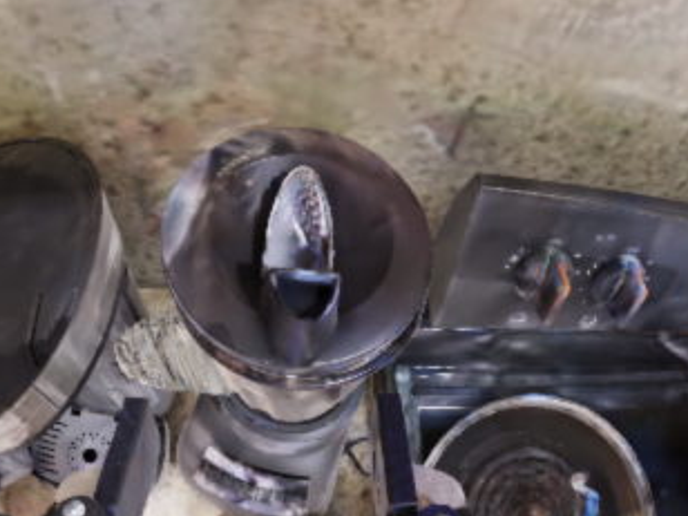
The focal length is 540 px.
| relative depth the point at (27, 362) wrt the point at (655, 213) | -0.092 metres. |
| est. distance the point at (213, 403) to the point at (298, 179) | 0.271 metres. |
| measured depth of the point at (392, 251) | 0.289 metres. |
